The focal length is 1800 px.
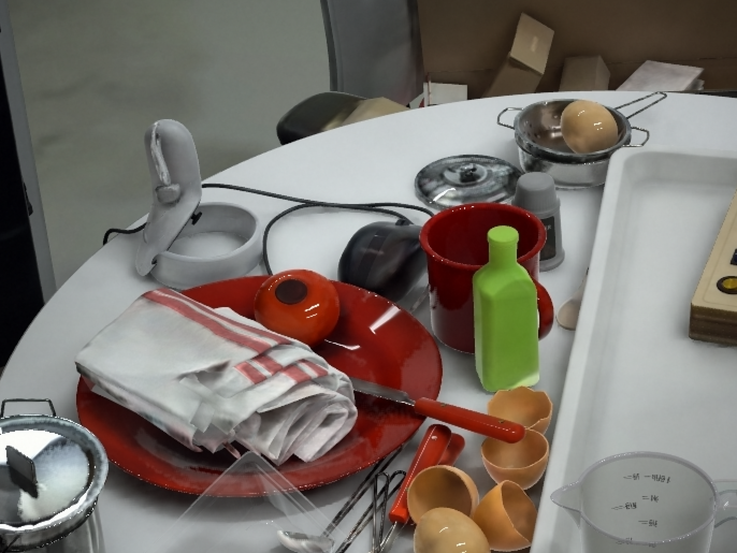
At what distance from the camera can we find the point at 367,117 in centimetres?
174.2

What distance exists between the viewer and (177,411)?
119.0 centimetres

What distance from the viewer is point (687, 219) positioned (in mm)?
1457

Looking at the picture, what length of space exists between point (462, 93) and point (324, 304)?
721mm

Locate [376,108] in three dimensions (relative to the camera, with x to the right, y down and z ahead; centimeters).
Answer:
(0.8, -16.3, 175.4)

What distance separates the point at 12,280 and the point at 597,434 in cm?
73.8

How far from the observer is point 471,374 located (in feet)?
4.284

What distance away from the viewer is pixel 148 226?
1437 mm

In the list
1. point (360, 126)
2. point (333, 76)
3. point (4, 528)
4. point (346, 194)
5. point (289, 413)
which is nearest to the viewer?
point (4, 528)

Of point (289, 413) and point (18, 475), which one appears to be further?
point (289, 413)

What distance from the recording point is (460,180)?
151.7 centimetres

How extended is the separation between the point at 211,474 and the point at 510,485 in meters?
0.203

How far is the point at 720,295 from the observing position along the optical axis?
4.299 ft

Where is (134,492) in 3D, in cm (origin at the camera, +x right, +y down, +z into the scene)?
(-15.7, 14.5, 121.3)

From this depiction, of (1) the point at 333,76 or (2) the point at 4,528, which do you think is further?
(1) the point at 333,76

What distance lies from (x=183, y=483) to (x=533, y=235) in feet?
1.074

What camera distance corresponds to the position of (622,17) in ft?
6.462
